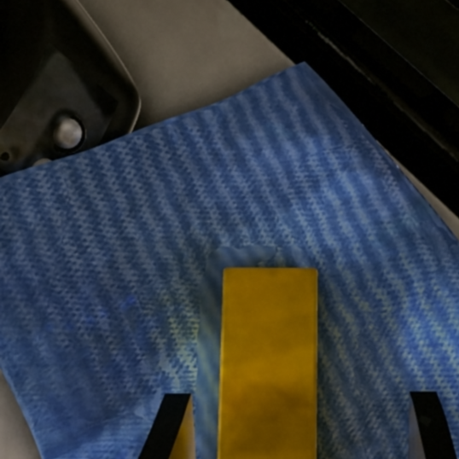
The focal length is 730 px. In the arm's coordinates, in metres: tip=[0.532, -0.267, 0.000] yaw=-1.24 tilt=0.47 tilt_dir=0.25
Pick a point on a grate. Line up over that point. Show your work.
Grate: at (452, 36)
Where the gripper would land: (302, 422)
Gap right in the image: about 0.043 m
Gap up in the image: about 0.110 m
Image right, in the arm's axes = (cos(yaw), sin(yaw)) = (cos(-1.24), sin(-1.24)) = (0.325, -0.946)
Image up, in the arm's axes = (-sin(yaw), cos(yaw)) = (0.946, 0.325)
Move = gap right * image right + gap up * image up = 0.043 * (0.325, -0.946) + 0.110 * (0.946, 0.325) = (0.118, -0.005) m
Target = tip + move = (0.532, -0.267) + (0.118, -0.005) = (0.650, -0.272) m
Distance to move = sqrt(0.118^2 + (-0.005)^2) = 0.118 m
Lined up before the move (within 0.02 m)? 0.118 >= 0.02, so no
